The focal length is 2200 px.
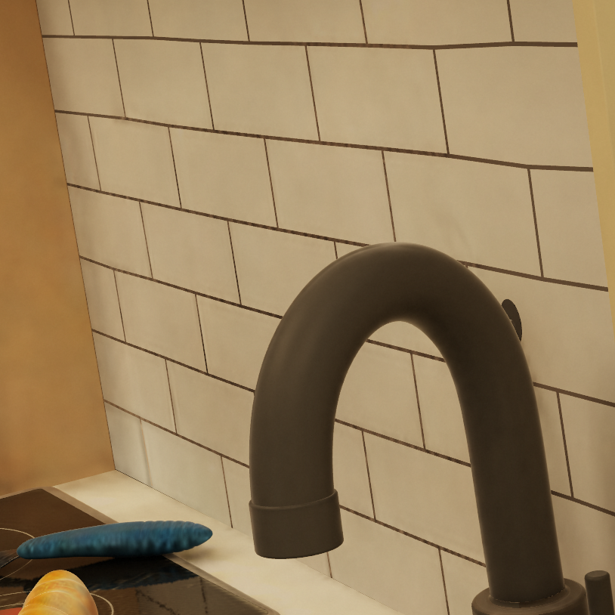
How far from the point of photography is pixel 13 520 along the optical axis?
104.5 centimetres

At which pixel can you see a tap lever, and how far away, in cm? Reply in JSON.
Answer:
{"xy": [599, 604], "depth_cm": 65.2}

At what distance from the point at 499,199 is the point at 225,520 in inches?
12.96

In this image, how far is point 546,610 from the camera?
679 mm

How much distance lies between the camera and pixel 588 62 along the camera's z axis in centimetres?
51.2

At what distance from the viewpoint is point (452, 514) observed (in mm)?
796

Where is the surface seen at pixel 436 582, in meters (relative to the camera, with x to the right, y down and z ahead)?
(0.048, 0.102, 0.820)

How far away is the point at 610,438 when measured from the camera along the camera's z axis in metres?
0.687

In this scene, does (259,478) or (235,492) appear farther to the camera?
(235,492)

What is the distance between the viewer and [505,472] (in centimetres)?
67.7

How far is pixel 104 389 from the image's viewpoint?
1112mm

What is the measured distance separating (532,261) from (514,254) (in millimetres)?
10

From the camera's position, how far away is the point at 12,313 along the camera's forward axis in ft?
3.576

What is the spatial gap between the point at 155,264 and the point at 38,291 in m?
0.107

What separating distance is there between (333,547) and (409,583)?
0.760 feet

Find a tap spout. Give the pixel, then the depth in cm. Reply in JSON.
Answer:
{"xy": [489, 404], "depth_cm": 67.3}

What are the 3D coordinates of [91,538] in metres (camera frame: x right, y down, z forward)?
(-0.094, 0.100, 0.955)

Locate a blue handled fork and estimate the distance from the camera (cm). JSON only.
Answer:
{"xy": [101, 536], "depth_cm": 95.4}

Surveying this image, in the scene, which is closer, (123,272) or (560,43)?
(560,43)

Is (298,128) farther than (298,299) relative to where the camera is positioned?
Yes
